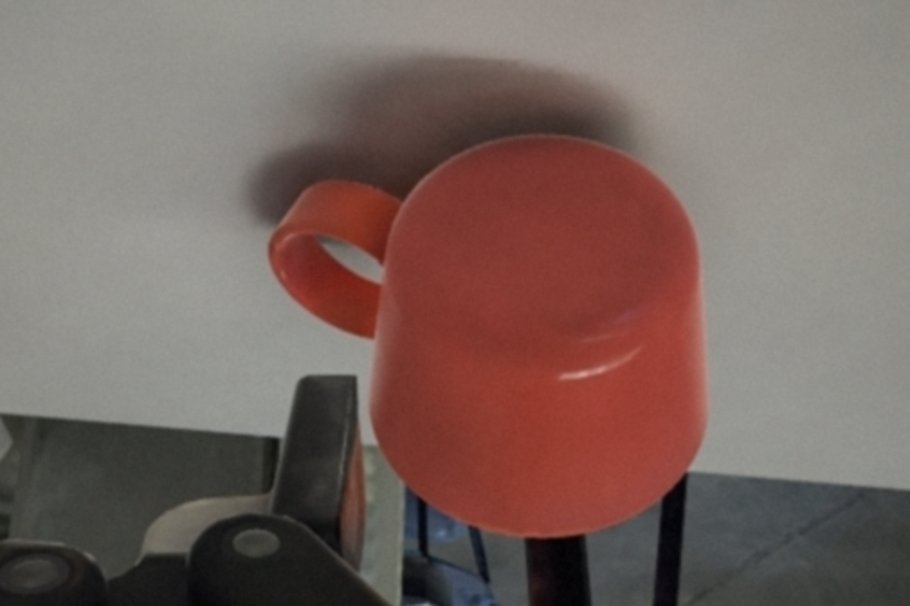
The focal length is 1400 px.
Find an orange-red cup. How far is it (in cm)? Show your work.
Location: (476, 370)
Opposite edges: (460, 153), (552, 537)
Apparent span = √((552 - 460)² + (537 - 153)²) = 395 px
Real span ≈ 6.2 cm
Distance = focal length × real span / apparent span = 1400 × 6.2 / 395 = 22.0 cm
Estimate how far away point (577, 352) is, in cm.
19.6
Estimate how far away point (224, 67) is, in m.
0.211
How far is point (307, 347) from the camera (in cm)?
29.0
